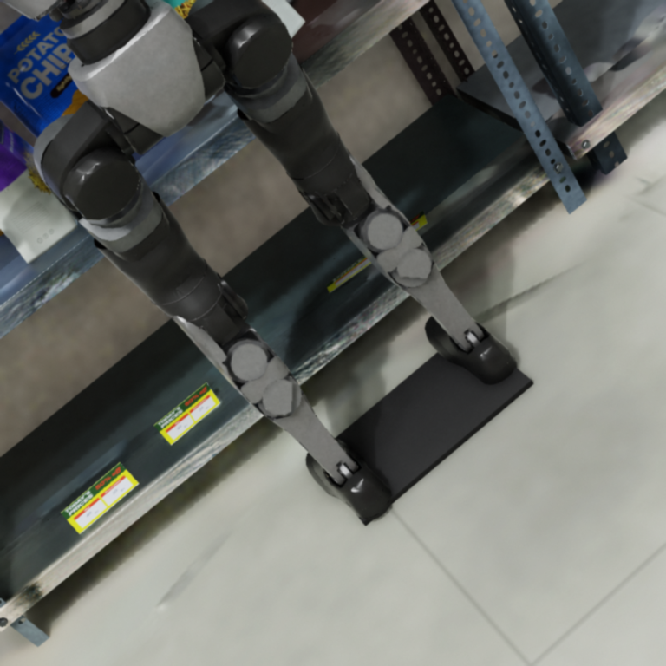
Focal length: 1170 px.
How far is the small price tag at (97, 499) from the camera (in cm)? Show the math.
Actual size ~ 11.9 cm
Edges: (70, 523), (129, 473)
Size in pixels = sqrt((129 - 70)**2 + (523 - 473)**2) = 77 px
Depth = focal length * actual size / size in pixels = 1170 * 11.9 / 77 = 180.8 cm
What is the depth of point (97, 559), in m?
1.910
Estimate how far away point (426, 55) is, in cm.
211.1
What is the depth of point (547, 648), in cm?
134.4
